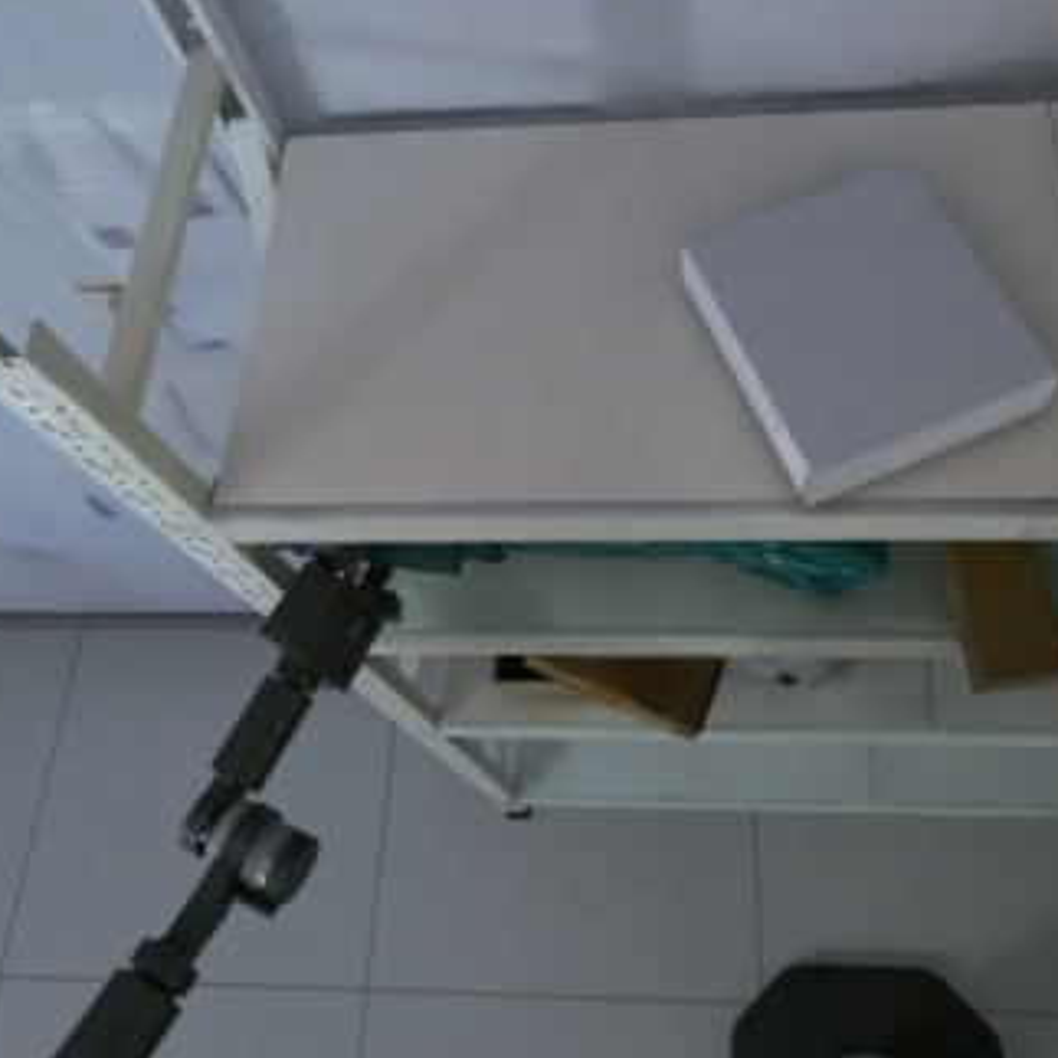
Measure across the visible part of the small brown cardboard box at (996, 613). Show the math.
Real size ≈ 9.6 cm
Edges: (953, 624), (1051, 600)
Size in the image = √((1051 - 953)² + (624 - 600)²) = 101 px
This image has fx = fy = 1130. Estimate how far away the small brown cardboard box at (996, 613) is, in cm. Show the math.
Depth = focal length × real size / size in the image = 1130 × 9.6 / 101 = 107.4 cm
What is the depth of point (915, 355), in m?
0.831
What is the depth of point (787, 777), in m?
2.225
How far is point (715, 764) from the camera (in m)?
2.251
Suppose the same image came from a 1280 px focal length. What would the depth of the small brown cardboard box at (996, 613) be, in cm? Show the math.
Depth = focal length × real size / size in the image = 1280 × 9.6 / 101 = 121.7 cm
